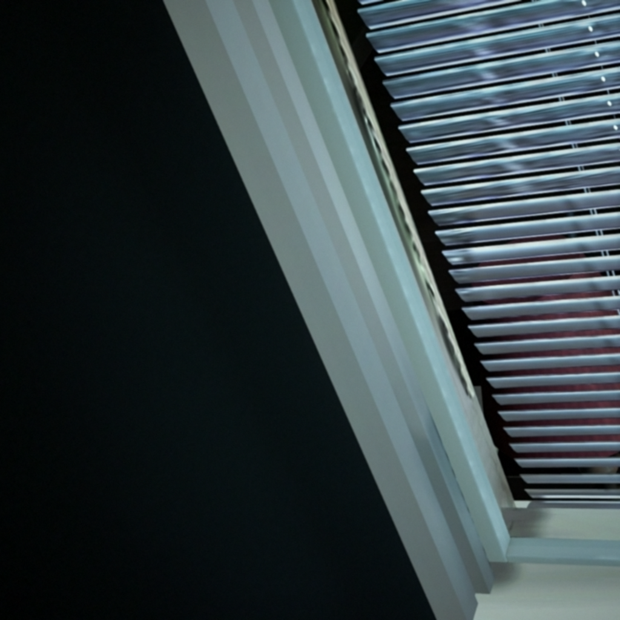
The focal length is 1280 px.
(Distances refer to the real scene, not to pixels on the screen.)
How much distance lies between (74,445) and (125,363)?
0.162m

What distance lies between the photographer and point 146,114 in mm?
1009

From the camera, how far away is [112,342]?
1201 mm

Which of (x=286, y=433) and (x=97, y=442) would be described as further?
(x=97, y=442)

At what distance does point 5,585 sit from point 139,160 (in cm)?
73.5

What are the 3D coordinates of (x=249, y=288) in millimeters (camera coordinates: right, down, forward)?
(-51, -18, 1093)

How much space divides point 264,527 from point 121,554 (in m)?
0.213

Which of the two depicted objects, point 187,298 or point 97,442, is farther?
point 97,442

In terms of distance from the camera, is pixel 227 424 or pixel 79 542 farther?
pixel 79 542

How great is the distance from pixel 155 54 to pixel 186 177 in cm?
11.1

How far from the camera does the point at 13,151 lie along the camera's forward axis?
1085mm

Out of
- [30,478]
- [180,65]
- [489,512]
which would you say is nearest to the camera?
[180,65]

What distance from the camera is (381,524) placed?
48.75 inches

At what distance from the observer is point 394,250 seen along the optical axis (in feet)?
3.400

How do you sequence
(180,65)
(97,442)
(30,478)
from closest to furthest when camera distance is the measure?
(180,65) < (97,442) < (30,478)

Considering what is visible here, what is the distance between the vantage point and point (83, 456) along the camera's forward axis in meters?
1.335

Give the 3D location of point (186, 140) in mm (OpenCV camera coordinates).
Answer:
(-97, -134, 1011)

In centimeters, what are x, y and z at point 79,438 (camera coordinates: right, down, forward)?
(-23.7, 13.2, 131.6)

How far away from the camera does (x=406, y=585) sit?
4.221ft

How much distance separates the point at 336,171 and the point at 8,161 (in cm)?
29.7

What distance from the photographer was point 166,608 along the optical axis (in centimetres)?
147.1

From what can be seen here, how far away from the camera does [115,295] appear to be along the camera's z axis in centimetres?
115.7

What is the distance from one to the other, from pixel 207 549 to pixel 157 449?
14.9 centimetres
